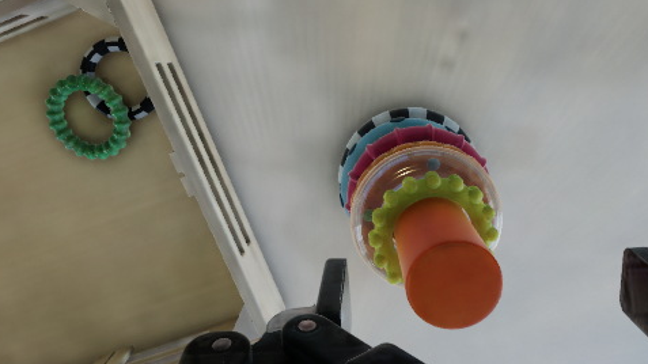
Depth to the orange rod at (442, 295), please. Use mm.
194
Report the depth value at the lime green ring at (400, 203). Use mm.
246
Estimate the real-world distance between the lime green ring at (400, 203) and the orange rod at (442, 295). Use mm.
63
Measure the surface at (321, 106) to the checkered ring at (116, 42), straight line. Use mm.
153
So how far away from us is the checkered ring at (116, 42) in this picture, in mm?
355
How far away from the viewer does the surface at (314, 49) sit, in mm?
360
